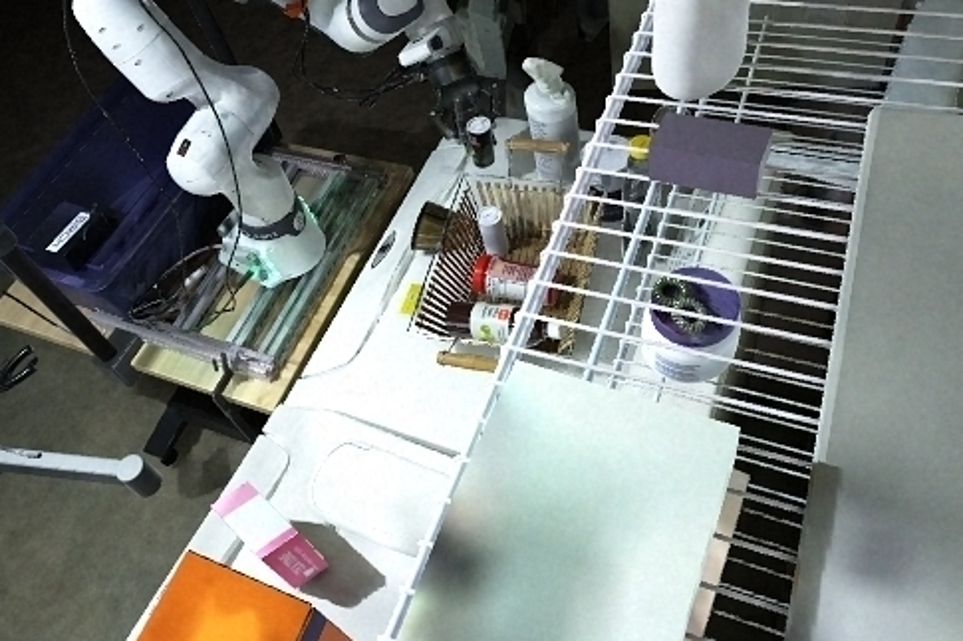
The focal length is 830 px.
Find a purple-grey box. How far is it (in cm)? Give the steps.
Location: (719, 167)
Endpoints: (649, 142), (765, 164)
Apparent size = √((765 - 649)² + (164 - 142)²) = 118 px
Physical size ≈ 7.3 cm
Distance from the camera = focal length · physical size / apparent size = 830 · 7.3 / 118 = 51.3 cm
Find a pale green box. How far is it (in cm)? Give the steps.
Location: (539, 564)
Endpoints: (445, 515), (696, 591)
Apparent size = √((696 - 445)² + (591 - 515)²) = 262 px
Physical size ≈ 12.1 cm
Distance from the camera = focal length · physical size / apparent size = 830 · 12.1 / 262 = 38.3 cm
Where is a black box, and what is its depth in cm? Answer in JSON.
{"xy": [66, 231], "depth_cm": 156.9}
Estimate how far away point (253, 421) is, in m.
2.13
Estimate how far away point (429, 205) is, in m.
1.43
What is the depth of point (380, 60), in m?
3.31
